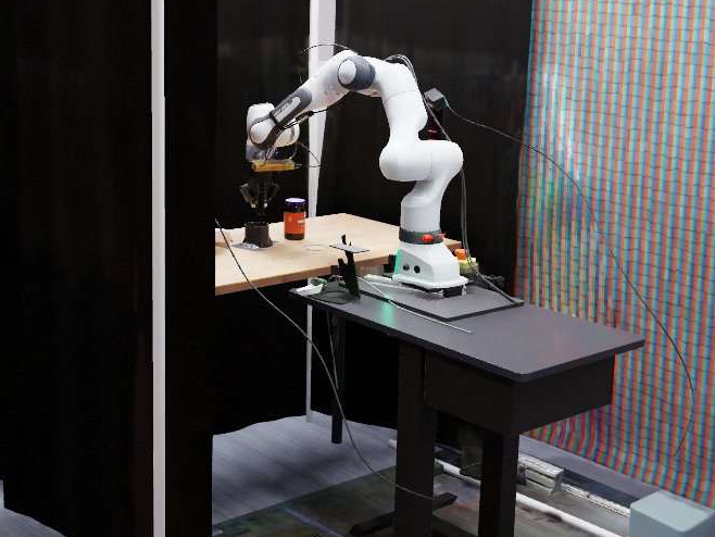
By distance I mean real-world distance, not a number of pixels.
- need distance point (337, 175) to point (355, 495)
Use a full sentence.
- Point (355, 495) lies at a distance from point (337, 175) of about 1.18 m.
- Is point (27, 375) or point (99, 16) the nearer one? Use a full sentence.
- Comparing how far point (27, 375) and point (99, 16) are from the camera, the nearer is point (99, 16).
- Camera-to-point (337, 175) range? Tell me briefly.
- Measured from the camera, point (337, 175) is 4.60 m away.
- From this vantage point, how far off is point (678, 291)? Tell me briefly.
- In camera coordinates, point (678, 291) has a depth of 3.82 m.
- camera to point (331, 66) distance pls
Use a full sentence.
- The distance from the camera to point (331, 66) comes out to 3.66 m.
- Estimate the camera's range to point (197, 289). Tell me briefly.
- The z-distance from the camera to point (197, 289) is 3.19 m.
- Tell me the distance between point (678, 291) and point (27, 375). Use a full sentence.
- A straight line from point (678, 291) to point (27, 375) would be 2.03 m long.
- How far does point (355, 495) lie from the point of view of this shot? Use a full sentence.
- Relative to the camera, point (355, 495) sits at a depth of 4.22 m.
